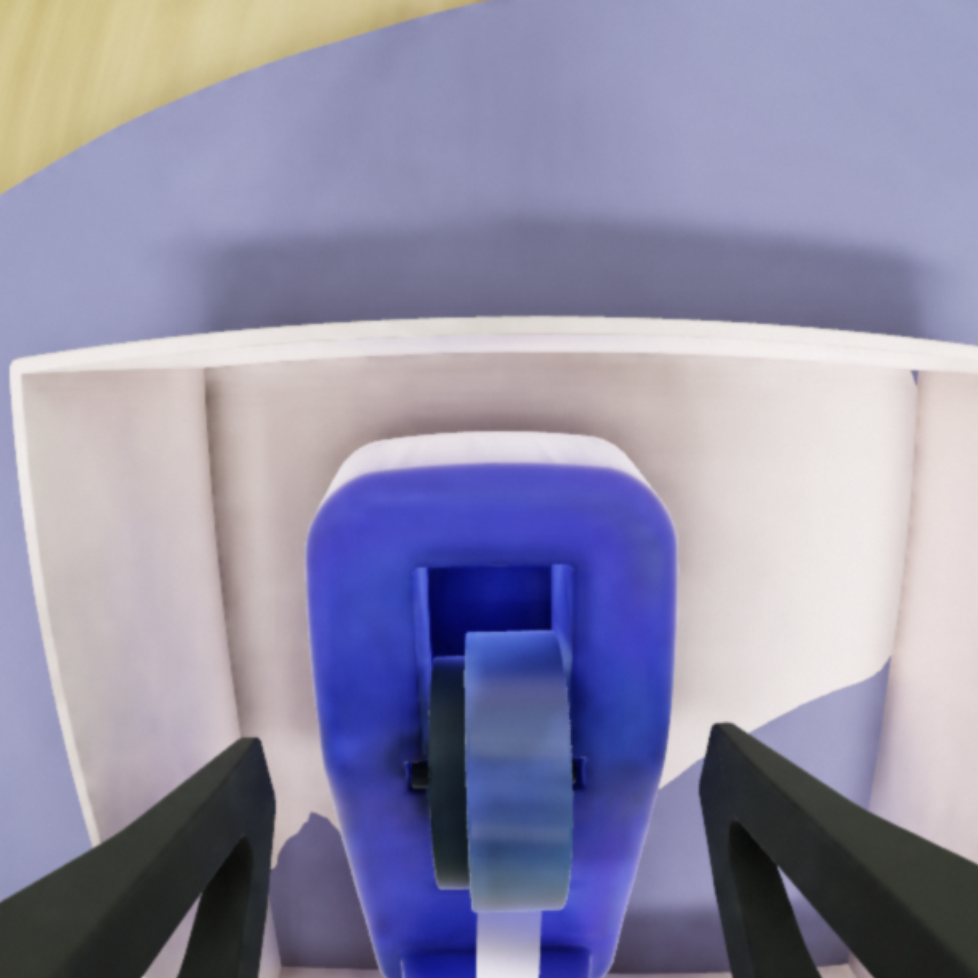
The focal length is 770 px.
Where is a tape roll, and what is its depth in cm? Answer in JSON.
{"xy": [488, 730], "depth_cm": 9.3}
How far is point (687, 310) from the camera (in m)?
0.14
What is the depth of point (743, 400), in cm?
14.3
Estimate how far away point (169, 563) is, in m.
0.12
